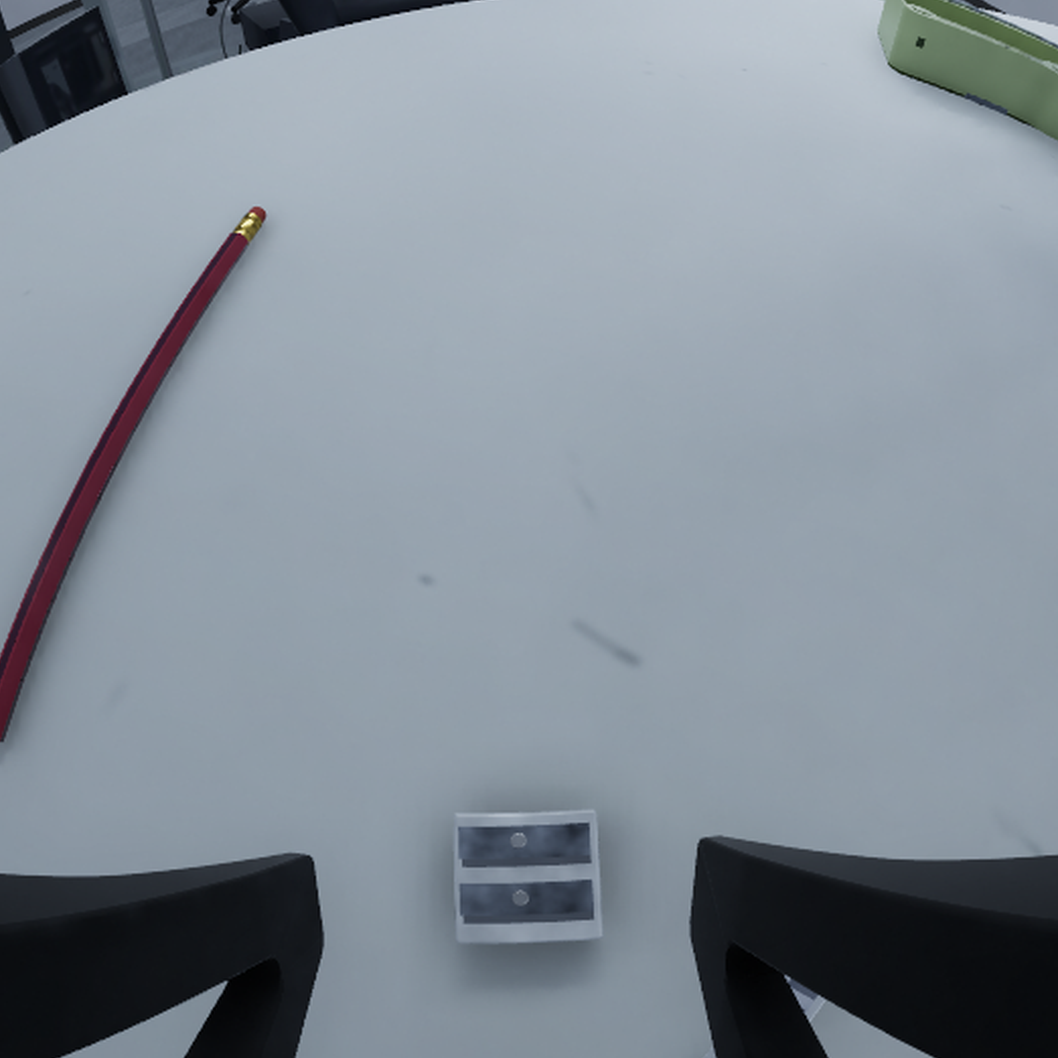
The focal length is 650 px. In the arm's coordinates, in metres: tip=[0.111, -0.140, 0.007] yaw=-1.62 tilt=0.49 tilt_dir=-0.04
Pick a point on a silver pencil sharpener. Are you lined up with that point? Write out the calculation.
Silver pencil sharpener: at (513, 870)
Spot straight below the gripper: (513, 882)
Offset right in the picture ~ 0.000 m
Offset up in the picture ~ 0.002 m
Picture right, in the arm's axes = (cos(yaw), sin(yaw)) = (cos(-1.62), sin(-1.62)) = (-0.049, -0.999)
Picture up, in the arm's axes = (-sin(yaw), cos(yaw)) = (0.999, -0.049)
Move = offset right * picture right + offset up * picture up = 0.000 * (-0.049, -0.999) + 0.002 * (0.999, -0.049) = (0.002, 0.000) m
Target = tip + move = (0.111, -0.140) + (0.002, 0.000) = (0.113, -0.140) m
Distance to move = sqrt(0.002**2 + 0.000**2) = 0.002 m
Lined up (within 0.02 m)? 0.002 < 0.02, so yes
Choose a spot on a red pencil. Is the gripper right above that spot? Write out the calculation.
Red pencil: at (193, 305)
Spot straight below the gripper: (513, 882)
Offset right in the picture ~ -0.103 m
Offset up in the picture ~ 0.149 m
Picture right, in the arm's axes = (cos(yaw), sin(yaw)) = (cos(-1.62), sin(-1.62)) = (-0.049, -0.999)
Picture up, in the arm's axes = (-sin(yaw), cos(yaw)) = (0.999, -0.049)
Move = offset right * picture right + offset up * picture up = -0.103 * (-0.049, -0.999) + 0.149 * (0.999, -0.049) = (0.154, 0.096) m
Target = tip + move = (0.111, -0.140) + (0.154, 0.096) = (0.265, -0.044) m
Distance to move = sqrt(0.154**2 + 0.096**2) = 0.181 m
Lined up (within 0.02 m)? 0.181 >= 0.02, so no
